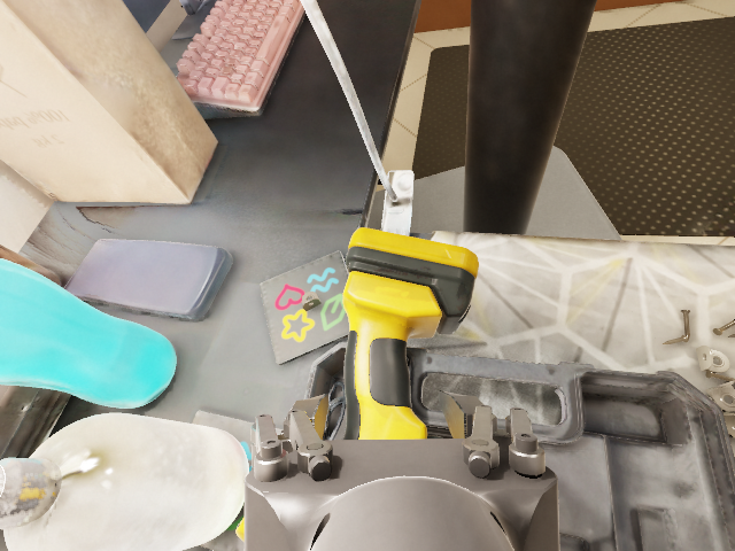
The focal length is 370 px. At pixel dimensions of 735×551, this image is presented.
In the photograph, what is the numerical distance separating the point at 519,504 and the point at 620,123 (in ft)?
5.150

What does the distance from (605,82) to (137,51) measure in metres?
1.608

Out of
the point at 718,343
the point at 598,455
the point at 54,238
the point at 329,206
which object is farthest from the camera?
the point at 54,238

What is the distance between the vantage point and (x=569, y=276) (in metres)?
0.301

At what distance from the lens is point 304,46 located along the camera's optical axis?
1.798 ft

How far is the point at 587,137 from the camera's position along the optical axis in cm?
127.9

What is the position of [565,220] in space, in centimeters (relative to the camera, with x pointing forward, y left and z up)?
(86.0, -46.6, 12.8)

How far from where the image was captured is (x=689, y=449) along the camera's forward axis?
0.697ft

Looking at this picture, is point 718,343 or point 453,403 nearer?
point 453,403

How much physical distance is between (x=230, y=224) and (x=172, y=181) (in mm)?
78

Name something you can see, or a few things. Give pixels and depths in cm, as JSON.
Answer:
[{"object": "turquoise water bottle", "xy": [75, 339], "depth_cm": 24.3}, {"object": "flat rectangular slab", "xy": [148, 266], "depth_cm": 37.8}, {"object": "dark grey coaster", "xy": [284, 292], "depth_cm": 34.5}, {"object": "yellow cordless drill", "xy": [391, 327], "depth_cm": 23.7}]

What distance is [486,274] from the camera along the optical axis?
31.7 cm

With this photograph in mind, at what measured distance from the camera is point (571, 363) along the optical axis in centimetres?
23.6

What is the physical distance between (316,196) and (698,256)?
13.54 inches

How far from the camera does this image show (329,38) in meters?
0.184

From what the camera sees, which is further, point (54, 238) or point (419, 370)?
point (54, 238)

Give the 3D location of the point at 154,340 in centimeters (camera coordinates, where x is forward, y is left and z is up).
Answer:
(31.3, 18.2, -5.6)

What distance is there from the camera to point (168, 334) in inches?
14.00
